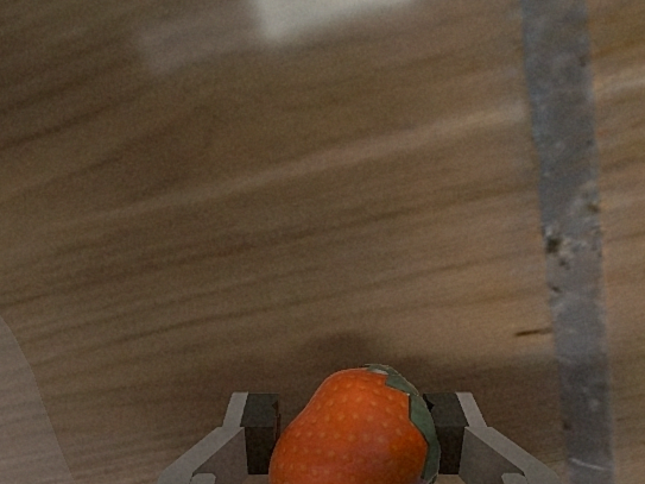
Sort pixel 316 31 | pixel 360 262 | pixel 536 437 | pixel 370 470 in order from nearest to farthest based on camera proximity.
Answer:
pixel 370 470 → pixel 316 31 → pixel 360 262 → pixel 536 437

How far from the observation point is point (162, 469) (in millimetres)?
204

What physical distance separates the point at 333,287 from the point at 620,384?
12.0 cm

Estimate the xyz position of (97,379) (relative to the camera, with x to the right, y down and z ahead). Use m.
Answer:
(-0.093, 0.057, 0.188)

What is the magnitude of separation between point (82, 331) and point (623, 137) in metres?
0.206

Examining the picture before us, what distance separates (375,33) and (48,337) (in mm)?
167

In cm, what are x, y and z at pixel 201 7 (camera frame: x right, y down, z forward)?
(-3.6, -7.0, 13.7)

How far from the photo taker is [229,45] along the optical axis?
140mm

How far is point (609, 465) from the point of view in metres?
0.191

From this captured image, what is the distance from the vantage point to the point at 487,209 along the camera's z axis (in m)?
0.154

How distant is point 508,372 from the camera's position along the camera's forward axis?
177 millimetres

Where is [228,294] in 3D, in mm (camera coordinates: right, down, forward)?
(-35, 20, 171)

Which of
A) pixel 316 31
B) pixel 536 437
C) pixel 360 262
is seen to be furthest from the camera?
pixel 536 437

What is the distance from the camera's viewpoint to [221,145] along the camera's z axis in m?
0.151

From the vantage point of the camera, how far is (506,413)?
0.184 metres

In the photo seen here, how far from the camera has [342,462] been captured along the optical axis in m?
0.117

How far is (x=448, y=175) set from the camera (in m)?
0.151

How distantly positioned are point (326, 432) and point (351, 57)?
0.359 ft

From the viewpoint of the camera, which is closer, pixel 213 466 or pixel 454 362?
pixel 213 466

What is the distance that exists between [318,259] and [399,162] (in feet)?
0.147

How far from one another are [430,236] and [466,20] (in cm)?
6.8

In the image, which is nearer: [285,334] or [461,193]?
[461,193]

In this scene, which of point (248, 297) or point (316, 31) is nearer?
point (316, 31)
